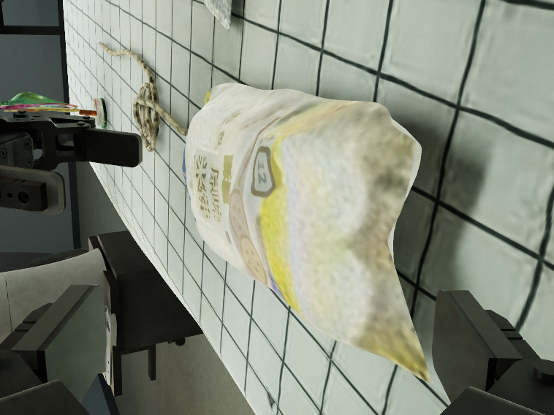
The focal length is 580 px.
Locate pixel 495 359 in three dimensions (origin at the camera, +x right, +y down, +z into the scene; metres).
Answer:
(0.042, 0.029, 0.111)

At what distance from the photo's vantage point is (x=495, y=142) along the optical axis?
194 millimetres

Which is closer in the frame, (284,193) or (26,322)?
(26,322)

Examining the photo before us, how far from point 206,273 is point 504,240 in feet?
1.036

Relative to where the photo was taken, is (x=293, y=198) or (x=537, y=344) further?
(x=293, y=198)

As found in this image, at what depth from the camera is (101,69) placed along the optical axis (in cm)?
77.4

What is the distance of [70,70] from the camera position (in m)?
1.018

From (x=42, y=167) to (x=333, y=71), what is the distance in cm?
21.5

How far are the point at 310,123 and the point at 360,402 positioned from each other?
0.474ft

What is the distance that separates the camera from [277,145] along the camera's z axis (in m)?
0.237

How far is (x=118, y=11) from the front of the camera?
0.651m

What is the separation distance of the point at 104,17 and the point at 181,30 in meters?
0.302

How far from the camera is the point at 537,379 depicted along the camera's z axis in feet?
0.336

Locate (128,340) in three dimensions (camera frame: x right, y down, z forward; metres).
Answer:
(-0.233, 0.208, 0.908)

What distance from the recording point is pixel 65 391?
8.7cm

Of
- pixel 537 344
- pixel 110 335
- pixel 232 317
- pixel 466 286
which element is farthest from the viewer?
pixel 110 335

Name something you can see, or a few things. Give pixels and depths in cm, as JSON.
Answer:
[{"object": "rope", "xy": [150, 134], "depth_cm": 53.7}]

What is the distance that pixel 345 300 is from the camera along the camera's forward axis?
0.227m
